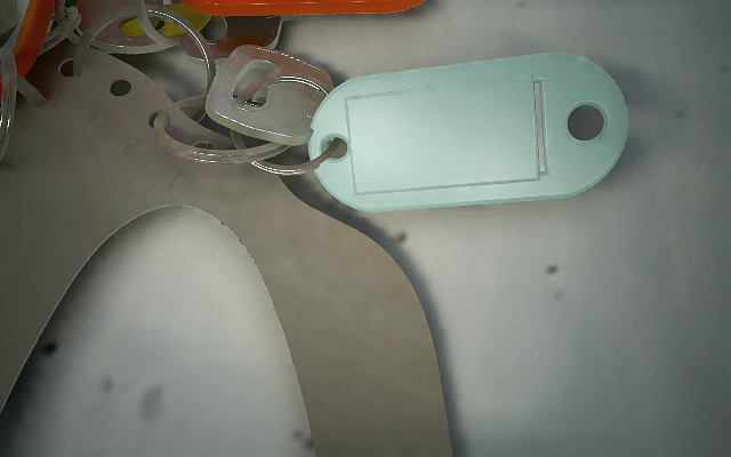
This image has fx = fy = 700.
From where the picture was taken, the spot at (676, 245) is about 12.0 cm away.
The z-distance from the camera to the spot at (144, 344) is 11.4 cm.
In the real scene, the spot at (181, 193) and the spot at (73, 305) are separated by 2.6 cm, point to point.
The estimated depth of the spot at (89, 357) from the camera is 11.3 cm.
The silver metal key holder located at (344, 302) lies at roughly 11.1 cm from the camera.
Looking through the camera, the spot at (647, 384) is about 11.1 cm away.
